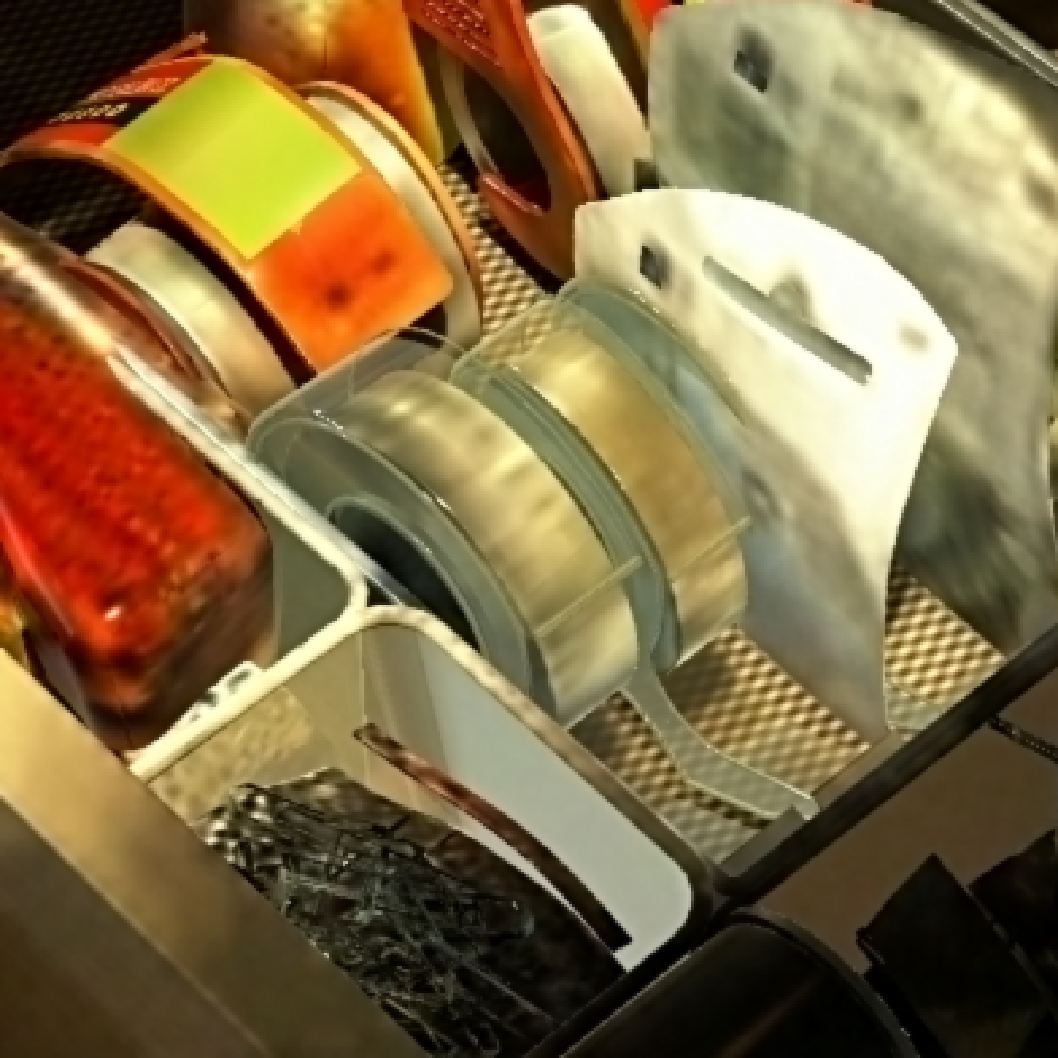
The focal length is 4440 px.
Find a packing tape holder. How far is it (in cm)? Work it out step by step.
Position in the image: (373, 241)
Endpoints: (140, 329), (394, 121)
Span in pixels = sqrt((394 - 140)^2 + (329 - 121)^2) = 328 px
Actual span ≈ 5.4 cm
Distance from the camera = focal length * actual span / span in pixels = 4440 * 5.4 / 328 = 73.1 cm
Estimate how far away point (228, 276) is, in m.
0.70
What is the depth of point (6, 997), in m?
0.58
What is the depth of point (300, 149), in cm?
69.4
